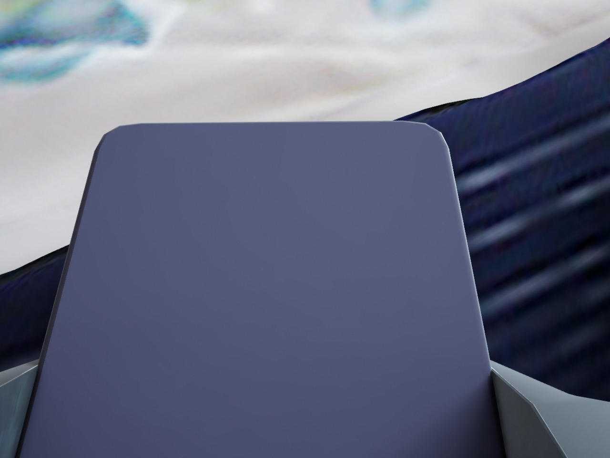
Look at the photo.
[request] What depth would a depth sensor at the camera report for the point at (318,376) (millimeters)?
[reply] About 117mm.
[request] What's the distance from my viewpoint to the point at (393,437) (millimeters)?
[reply] About 111mm.
[request] Can you tell how far the point at (18,232) is from the camera (millimeters)?
[reply] About 213mm.
